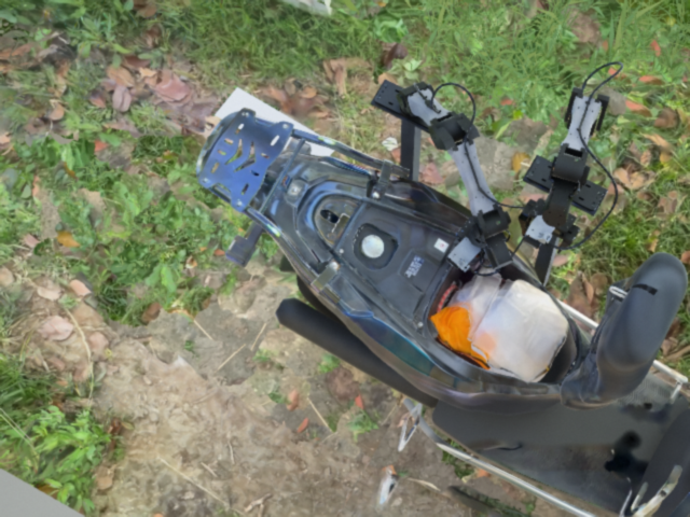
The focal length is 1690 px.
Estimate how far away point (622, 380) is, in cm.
392.9
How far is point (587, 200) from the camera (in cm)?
441.8
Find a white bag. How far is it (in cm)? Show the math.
Pixel: (509, 343)
Endpoints: (472, 279), (549, 368)
Span in pixels = √((549 - 472)² + (368 - 279)²) = 118 px
True span ≈ 31.5 cm
Distance = focal length · true span / span in pixels = 1690 · 31.5 / 118 = 451.1 cm
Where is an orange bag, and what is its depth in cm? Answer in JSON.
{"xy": [445, 321], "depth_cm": 445.2}
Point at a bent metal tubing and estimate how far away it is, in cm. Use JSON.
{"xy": [650, 507], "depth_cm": 422.4}
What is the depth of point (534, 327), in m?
4.39
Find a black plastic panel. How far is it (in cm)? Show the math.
Pixel: (410, 287)
Endpoints: (340, 240), (438, 283)
Span in pixels = √((438 - 340)² + (283 - 240)²) = 107 px
True span ≈ 28.5 cm
Distance = focal length · true span / span in pixels = 1690 · 28.5 / 107 = 450.1 cm
